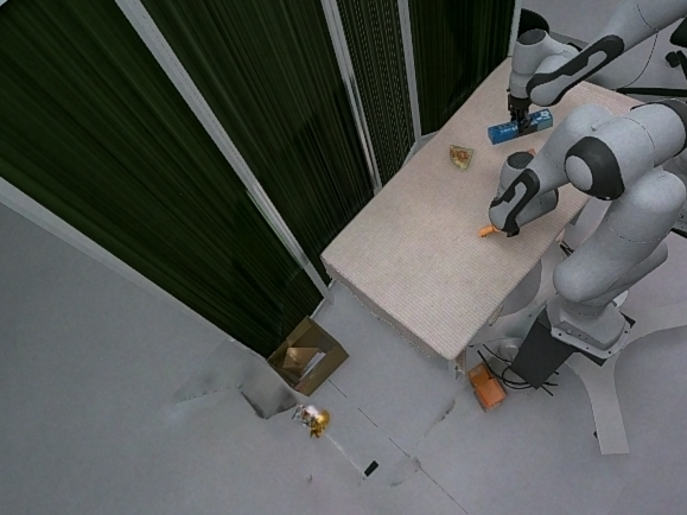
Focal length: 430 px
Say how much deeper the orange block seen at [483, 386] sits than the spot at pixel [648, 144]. Around 114.1cm.
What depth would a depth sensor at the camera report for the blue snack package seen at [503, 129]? Around 145.6cm.
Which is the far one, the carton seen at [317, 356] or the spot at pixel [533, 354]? The carton seen at [317, 356].
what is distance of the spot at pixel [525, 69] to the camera Around 122.2cm.
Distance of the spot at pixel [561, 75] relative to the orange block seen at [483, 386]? Around 127.5cm.
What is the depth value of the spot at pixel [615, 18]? Around 98.6cm.
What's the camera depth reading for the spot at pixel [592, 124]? Around 79.7cm.
